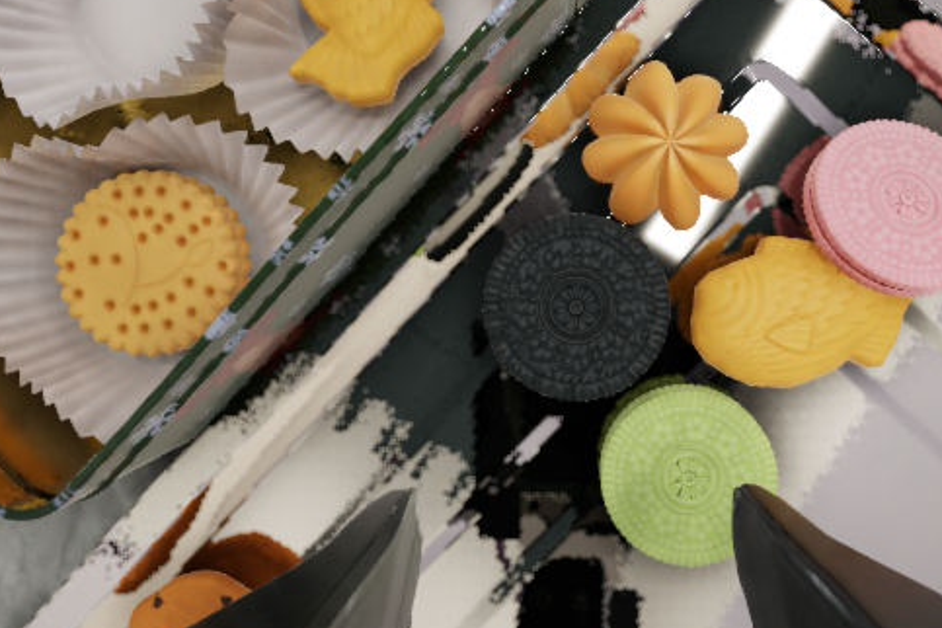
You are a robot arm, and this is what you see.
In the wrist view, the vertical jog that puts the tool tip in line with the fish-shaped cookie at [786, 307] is 4.5 cm up.
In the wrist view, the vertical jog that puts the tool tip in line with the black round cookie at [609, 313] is 4.3 cm up.
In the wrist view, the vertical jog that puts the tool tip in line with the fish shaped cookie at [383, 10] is 11.5 cm up.
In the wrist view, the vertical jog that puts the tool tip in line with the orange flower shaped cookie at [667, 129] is 8.8 cm up.
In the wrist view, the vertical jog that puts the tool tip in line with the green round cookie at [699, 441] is 1.1 cm up.
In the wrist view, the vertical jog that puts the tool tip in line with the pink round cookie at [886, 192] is 7.2 cm up.
